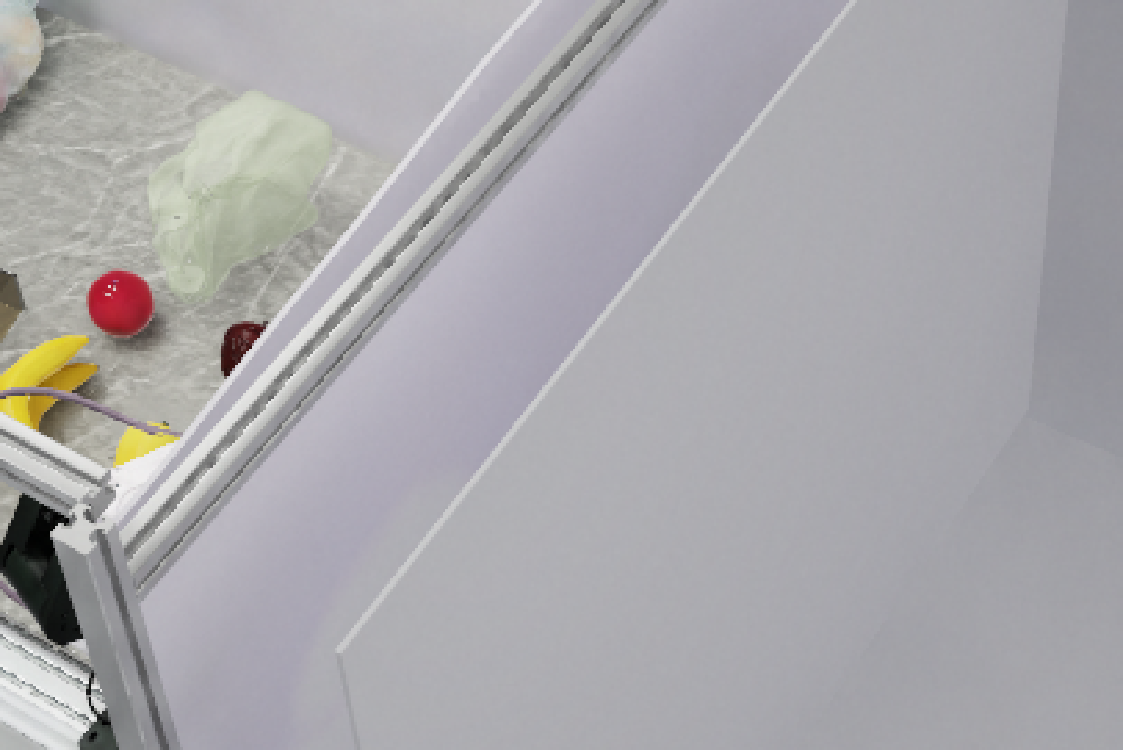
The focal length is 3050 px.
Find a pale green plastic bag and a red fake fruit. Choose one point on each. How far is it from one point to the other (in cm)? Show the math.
Pale green plastic bag: at (261, 159), depth ≈ 327.3 cm
Red fake fruit: at (114, 311), depth ≈ 325.8 cm
Gap across the image ≈ 22.6 cm
Depth gap = 327.3 - 325.8 = 1.5 cm
Distance = sqrt(gap across the image^2 + depth gap^2) = sqrt(22.6^2 + 1.5^2) = 22.6 cm
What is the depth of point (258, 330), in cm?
321.3
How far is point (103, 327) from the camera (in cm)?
327.6
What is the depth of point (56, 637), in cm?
261.8
